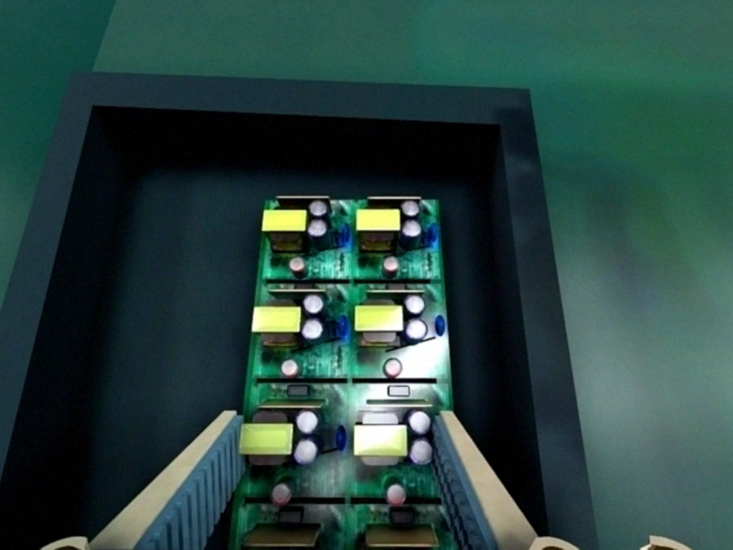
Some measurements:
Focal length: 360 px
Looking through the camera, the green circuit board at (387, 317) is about 5.0 in away.
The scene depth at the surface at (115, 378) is 5.7 in.
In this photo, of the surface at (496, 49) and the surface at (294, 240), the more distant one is the surface at (496, 49).
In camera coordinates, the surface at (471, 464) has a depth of 3.5 in.
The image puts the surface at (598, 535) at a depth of 5.2 in.
